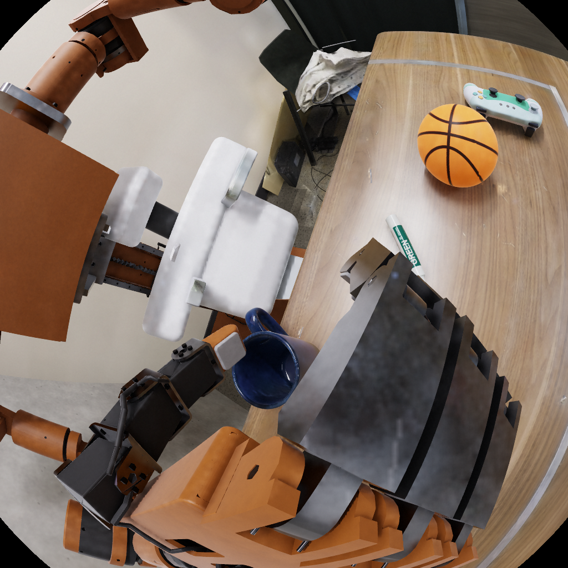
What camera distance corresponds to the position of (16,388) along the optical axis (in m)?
0.504

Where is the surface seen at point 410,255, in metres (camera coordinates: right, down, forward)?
(0.160, -0.036, 0.292)

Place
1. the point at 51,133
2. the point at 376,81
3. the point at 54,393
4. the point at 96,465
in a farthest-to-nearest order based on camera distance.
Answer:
the point at 54,393
the point at 376,81
the point at 51,133
the point at 96,465

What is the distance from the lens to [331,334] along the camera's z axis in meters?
0.082

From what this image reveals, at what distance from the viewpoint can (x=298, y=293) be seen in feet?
1.231

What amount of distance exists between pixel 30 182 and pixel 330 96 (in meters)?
1.248

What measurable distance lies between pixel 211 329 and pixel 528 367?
1.508 metres

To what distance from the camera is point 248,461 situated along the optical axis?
0.056 metres

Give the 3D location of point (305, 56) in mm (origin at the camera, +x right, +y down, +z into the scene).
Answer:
(116, -1241, 984)

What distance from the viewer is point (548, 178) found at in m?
0.212

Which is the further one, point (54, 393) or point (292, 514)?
point (54, 393)

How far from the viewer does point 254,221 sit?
0.619 m

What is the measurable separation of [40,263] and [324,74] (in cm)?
144.8

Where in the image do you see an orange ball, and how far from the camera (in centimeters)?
[467, 161], 21.4 centimeters

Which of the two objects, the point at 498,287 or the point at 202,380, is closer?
the point at 202,380

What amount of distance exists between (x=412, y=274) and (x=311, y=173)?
1611 mm

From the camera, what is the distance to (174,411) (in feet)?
0.466

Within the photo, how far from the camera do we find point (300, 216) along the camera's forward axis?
1.492m
